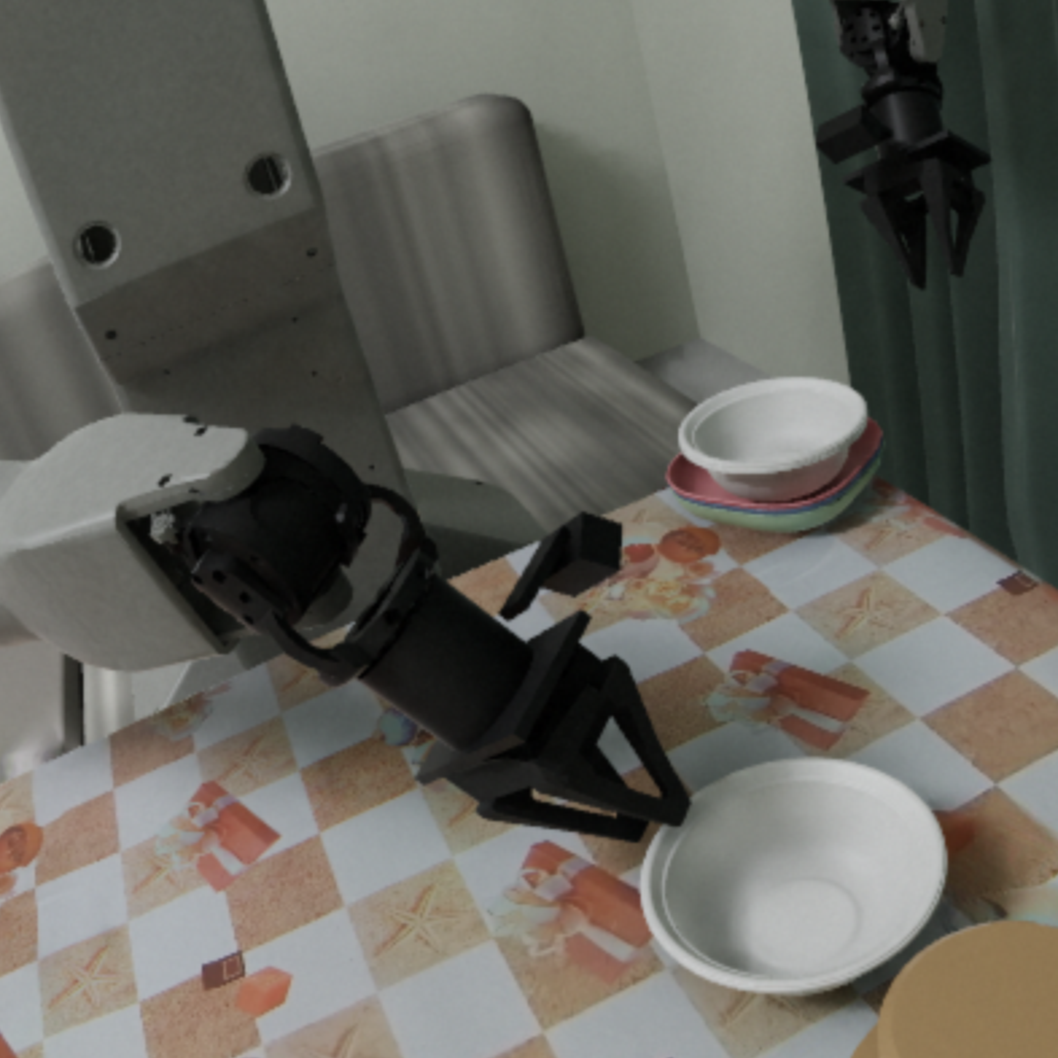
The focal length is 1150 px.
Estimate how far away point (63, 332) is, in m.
1.693
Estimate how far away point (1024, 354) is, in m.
1.172
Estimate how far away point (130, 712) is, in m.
1.397
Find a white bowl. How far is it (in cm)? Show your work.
Pixel: (814, 889)
Edge pixels: (640, 876), (944, 876)
Size in the image = 944 − 640 = 304 px
Physical size ≈ 13.5 cm
Depth = focal length × physical size ÷ size in the image = 1150 × 13.5 ÷ 304 = 51.1 cm
